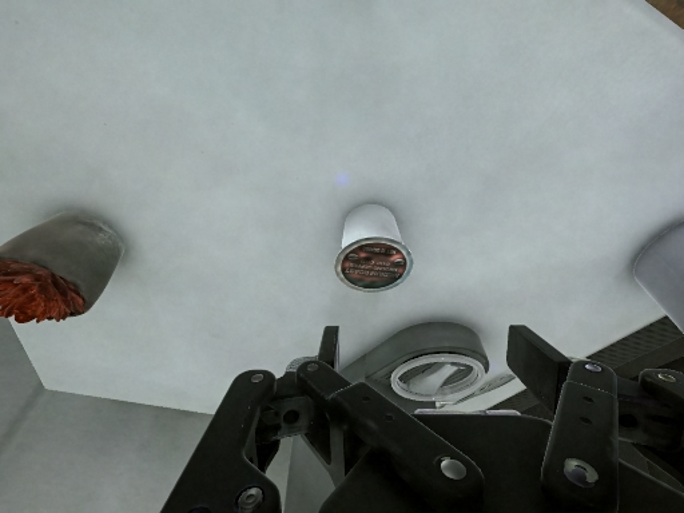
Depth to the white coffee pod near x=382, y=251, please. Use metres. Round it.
Roughly 0.19 m
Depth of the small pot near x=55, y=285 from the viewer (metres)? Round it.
Roughly 0.19 m
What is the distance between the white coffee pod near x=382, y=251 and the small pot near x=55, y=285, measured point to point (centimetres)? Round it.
Roughly 20 cm
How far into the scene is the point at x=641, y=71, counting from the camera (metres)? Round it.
Roughly 0.16 m
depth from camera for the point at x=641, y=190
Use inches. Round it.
Roughly 8 in
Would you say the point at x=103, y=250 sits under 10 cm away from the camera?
No
